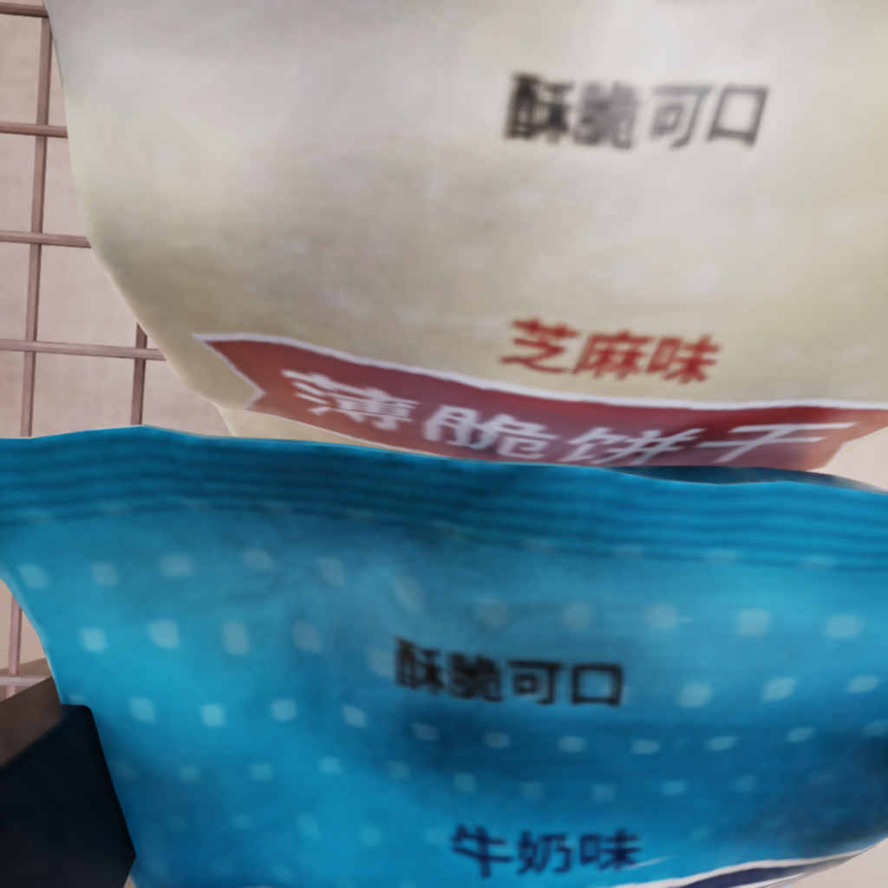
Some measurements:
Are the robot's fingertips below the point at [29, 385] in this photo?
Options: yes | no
yes

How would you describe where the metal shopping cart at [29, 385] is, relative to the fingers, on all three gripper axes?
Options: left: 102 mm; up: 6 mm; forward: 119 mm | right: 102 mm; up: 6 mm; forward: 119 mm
left: 102 mm; up: 6 mm; forward: 119 mm

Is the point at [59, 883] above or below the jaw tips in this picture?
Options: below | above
below

